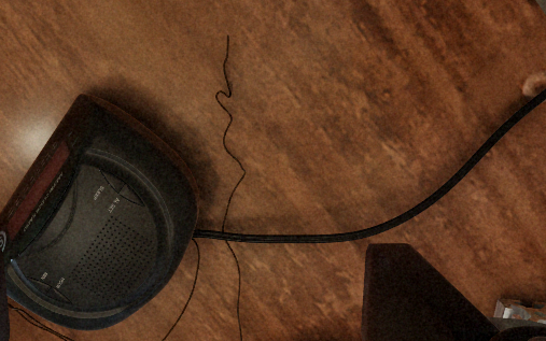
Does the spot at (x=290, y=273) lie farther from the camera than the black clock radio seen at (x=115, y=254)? yes
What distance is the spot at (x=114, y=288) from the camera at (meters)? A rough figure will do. 0.31 meters
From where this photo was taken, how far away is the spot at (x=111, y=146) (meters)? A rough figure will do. 0.29 meters
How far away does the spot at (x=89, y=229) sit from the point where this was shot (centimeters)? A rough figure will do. 29 centimeters
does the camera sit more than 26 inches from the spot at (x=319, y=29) no
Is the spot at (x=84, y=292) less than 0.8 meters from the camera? yes
